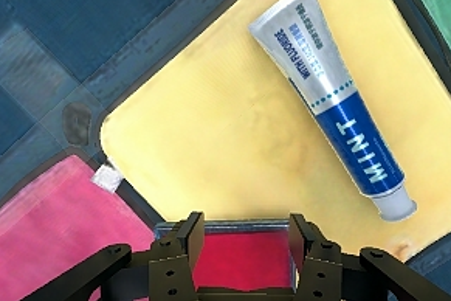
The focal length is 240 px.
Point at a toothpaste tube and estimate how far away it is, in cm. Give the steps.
Location: (318, 81)
Edges: (277, 2), (372, 196)
Span in the image = sqrt((372 - 277)**2 + (196 - 2)**2) = 216 px
Actual span ~ 16.9 cm
Depth = focal length * actual span / span in the image = 240 * 16.9 / 216 = 18.8 cm
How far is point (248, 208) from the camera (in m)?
0.228
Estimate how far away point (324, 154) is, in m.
0.220
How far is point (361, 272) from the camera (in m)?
0.094
